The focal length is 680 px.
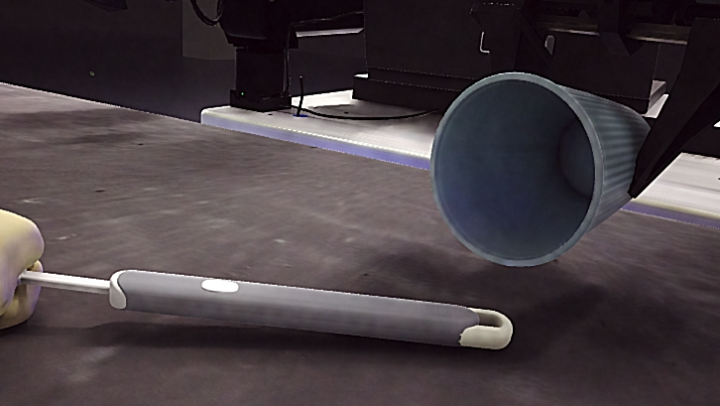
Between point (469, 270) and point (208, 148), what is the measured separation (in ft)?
1.08

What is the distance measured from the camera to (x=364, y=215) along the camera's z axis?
451 mm

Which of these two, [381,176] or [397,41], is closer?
[381,176]

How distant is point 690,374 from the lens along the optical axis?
0.900 feet

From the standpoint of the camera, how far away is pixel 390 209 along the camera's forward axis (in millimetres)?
469

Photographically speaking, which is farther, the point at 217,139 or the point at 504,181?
the point at 217,139

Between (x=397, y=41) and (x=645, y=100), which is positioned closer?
(x=645, y=100)

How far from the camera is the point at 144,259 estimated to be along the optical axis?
1.128 ft

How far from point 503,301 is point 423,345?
6.9 centimetres

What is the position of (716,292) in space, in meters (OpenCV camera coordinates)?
(0.188, 0.047, 0.366)

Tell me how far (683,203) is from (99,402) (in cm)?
48.4

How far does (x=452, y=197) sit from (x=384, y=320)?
0.289 ft

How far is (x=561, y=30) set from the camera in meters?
0.37

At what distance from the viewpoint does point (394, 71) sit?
0.91 m

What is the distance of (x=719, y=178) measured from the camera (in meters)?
0.65

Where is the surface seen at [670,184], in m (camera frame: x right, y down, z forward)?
(0.274, -0.016, 0.614)

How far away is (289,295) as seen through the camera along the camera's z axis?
27.1 cm
